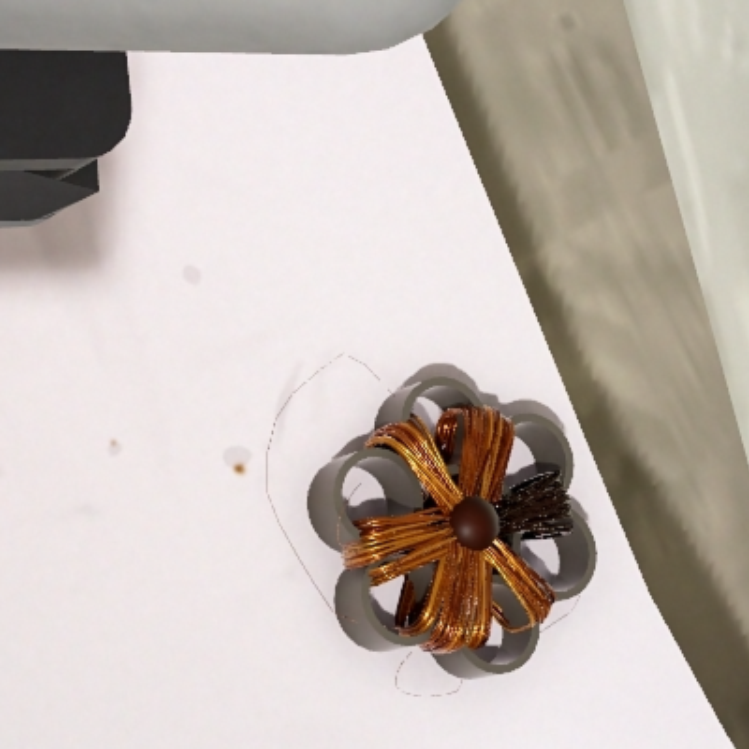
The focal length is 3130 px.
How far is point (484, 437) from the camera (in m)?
0.68
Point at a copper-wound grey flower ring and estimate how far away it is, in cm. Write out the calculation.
Position in the image: (474, 525)
Endpoints: (413, 385), (493, 675)
Size in pixels = √((493 − 413)² + (675 − 385)²) = 301 px
Real size ≈ 6.5 cm
Distance = focal length × real size ÷ size in pixels = 3130 × 6.5 ÷ 301 = 67.6 cm
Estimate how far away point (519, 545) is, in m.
0.68
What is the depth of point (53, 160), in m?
0.34
